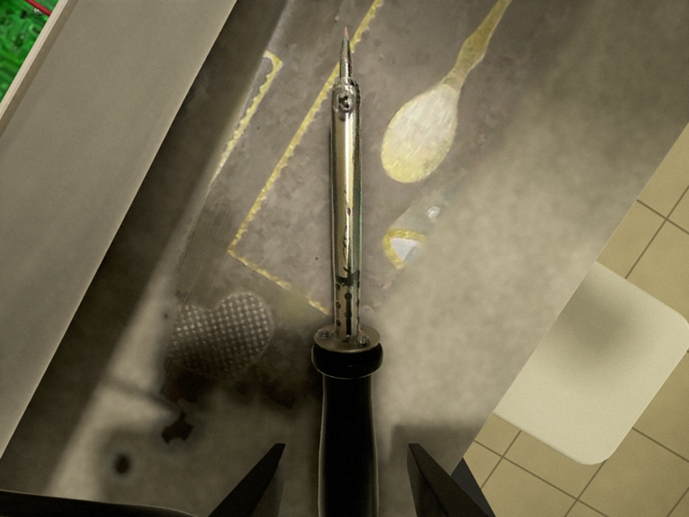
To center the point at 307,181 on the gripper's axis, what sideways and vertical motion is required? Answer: 1.6 cm left, 10.5 cm up
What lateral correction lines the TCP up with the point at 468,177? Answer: 4.9 cm right
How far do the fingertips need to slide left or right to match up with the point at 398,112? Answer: 2.0 cm right
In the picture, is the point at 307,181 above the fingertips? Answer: yes
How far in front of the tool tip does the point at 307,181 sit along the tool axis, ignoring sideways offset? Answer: 1.3 cm
